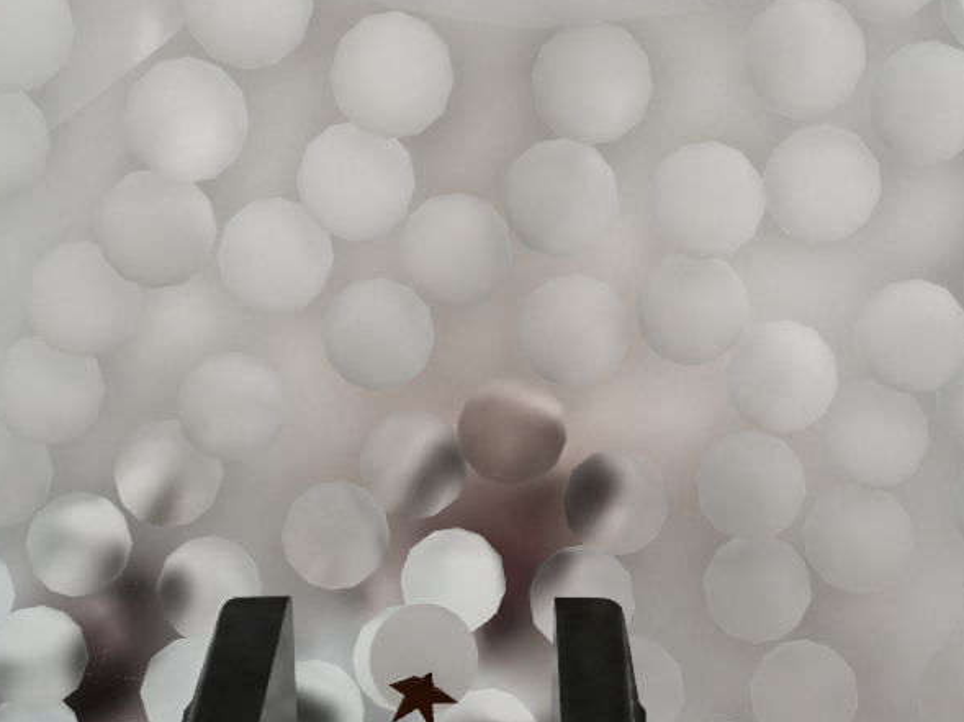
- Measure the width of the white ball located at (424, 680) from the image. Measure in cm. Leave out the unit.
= 1.2
